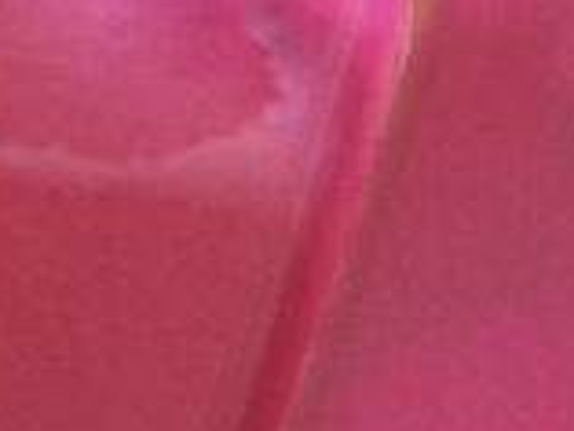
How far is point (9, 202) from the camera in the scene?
25.4 centimetres

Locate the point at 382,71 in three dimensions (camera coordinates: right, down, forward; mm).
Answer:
(8, -12, 287)

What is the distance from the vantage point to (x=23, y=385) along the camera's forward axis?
239mm

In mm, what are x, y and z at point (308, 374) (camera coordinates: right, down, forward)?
(1, 10, 221)

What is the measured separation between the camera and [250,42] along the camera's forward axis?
0.272 m

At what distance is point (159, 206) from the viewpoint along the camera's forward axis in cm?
25.5

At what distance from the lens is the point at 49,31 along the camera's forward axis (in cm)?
27.1

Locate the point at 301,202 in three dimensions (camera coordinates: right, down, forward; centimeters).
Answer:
(0.1, -0.1, 26.2)

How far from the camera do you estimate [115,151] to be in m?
0.260

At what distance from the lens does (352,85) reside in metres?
0.276

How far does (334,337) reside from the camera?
222 millimetres

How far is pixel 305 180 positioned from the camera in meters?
0.263
